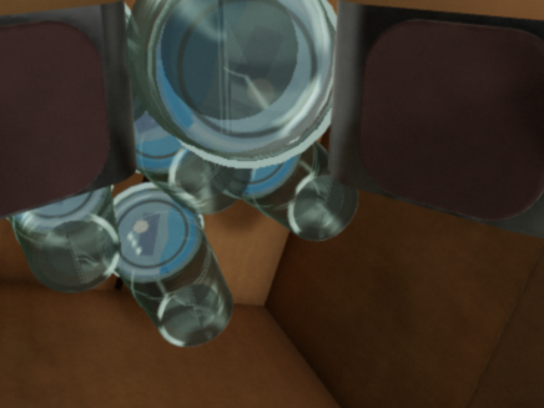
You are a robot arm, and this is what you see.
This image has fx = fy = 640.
The direct distance between the clear water cup @ (240, 102) and the surface at (71, 58) works out to 30 millimeters.
The clear water cup @ (240, 102) has a depth from the camera of 114 millimeters.
Going straight from the surface at (237, 361) to the surface at (418, 194) covers 249 millimeters.
Looking at the surface at (457, 139) and the surface at (227, 392), what sits nearer the lens is the surface at (457, 139).
The distance between the lens and the surface at (71, 58) is 103 millimeters.
